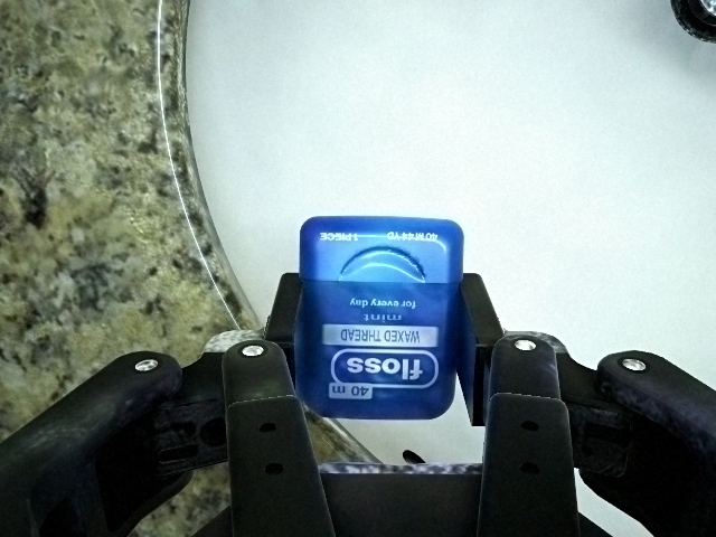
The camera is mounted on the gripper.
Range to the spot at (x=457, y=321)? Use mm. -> around 153mm
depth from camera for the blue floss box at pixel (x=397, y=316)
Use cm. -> around 15.0cm
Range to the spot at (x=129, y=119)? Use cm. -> around 23.8cm
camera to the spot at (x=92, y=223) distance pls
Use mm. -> around 244mm
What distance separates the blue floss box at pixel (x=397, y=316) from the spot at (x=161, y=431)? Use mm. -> around 61mm
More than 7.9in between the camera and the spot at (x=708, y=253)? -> yes
